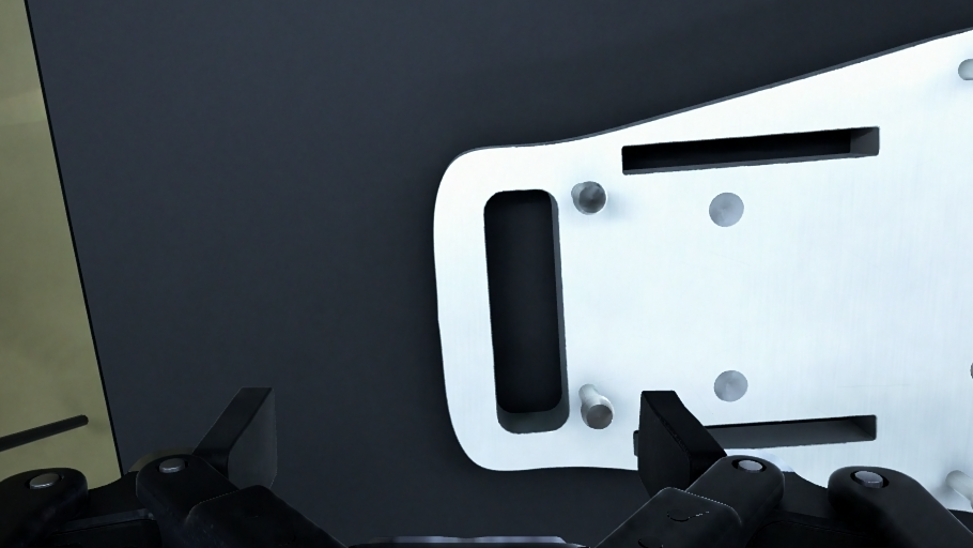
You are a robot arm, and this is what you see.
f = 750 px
The spot at (536, 43), left of the hand or right of it?
Answer:
right
What is the forward (approach-axis) distance from the jaw tips to the spot at (536, 43), in cm? Digits only.
Answer:
12.4
What distance along the pointing axis separates the jaws from the spot at (858, 408), in cm? Digits only.
Answer:
10.0
how much left or right till im lined up with the spot at (858, 408)
In cm, please. Digits only. Count right as positive.
Answer:
+15.7
